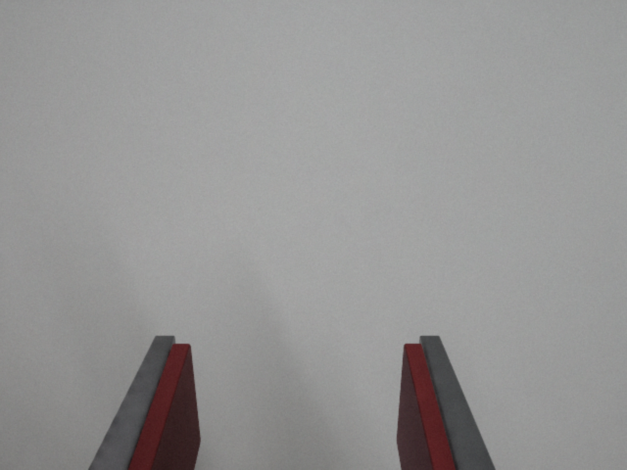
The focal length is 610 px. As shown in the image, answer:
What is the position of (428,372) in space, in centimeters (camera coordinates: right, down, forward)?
(1.9, 2.3, 10.0)

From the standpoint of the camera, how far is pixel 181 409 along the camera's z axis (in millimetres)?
100

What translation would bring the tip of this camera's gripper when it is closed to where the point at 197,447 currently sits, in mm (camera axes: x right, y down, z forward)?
(-19, 11, 1)

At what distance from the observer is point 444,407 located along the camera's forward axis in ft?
0.299

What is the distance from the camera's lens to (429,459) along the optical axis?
84mm

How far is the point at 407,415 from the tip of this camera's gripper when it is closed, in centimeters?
2.1

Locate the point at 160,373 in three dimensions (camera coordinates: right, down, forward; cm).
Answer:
(-2.5, 2.3, 9.9)

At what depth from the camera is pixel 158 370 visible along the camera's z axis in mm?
99

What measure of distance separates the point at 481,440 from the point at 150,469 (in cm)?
4.6

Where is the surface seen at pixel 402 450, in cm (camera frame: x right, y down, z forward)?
(1.6, 3.9, 11.0)

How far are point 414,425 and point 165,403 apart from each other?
39 mm

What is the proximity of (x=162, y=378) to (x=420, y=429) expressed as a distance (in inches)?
1.64

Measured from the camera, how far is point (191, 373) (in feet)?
0.356

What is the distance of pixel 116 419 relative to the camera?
0.292 ft

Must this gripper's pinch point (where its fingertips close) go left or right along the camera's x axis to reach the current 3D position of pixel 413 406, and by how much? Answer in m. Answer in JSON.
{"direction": "right", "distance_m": 0.019}

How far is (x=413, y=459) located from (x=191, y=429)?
4.0cm

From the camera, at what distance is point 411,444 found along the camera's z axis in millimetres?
99

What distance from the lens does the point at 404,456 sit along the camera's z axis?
107 mm

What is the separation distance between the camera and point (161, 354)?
103 millimetres

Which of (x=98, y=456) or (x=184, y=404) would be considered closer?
(x=98, y=456)
